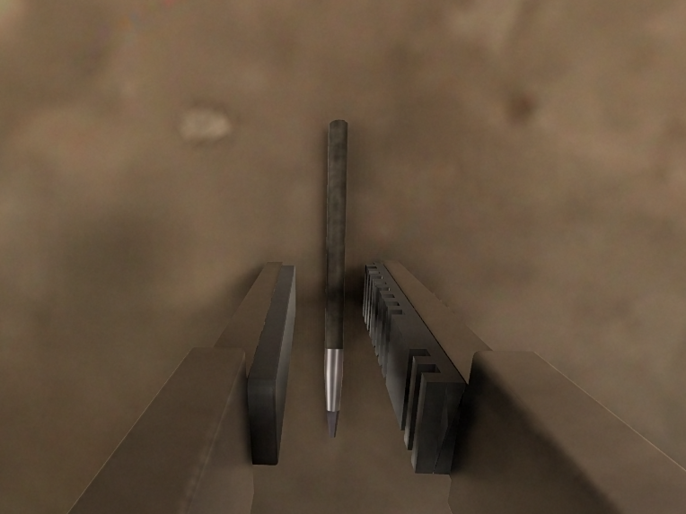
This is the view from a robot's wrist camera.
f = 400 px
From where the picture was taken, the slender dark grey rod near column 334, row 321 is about 9 cm away.
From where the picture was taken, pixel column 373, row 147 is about 10 cm away.
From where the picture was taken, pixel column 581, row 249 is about 10 cm away.
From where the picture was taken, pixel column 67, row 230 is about 9 cm away.
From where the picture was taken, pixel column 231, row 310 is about 10 cm away.
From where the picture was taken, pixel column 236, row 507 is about 3 cm away.
